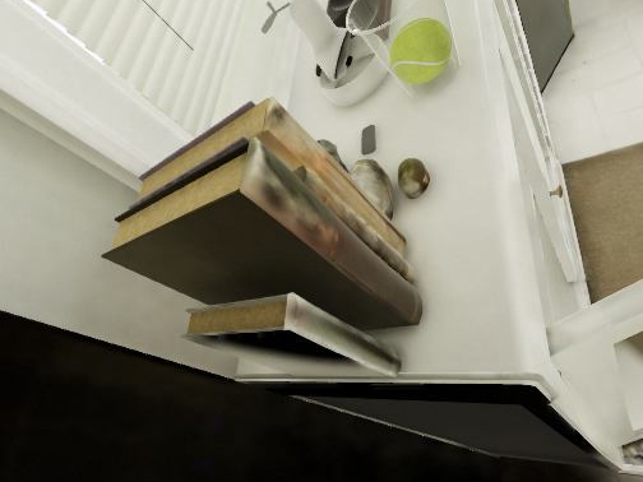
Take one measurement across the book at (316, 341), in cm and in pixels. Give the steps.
Actual size: about 16.2 cm
Edge pixels: (209, 306), (400, 369)
Size in pixels = sqrt((400 - 209)^2 + (369 - 306)^2) = 201 px
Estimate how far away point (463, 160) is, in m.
0.358
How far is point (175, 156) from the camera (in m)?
0.293
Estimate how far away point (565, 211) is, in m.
1.375
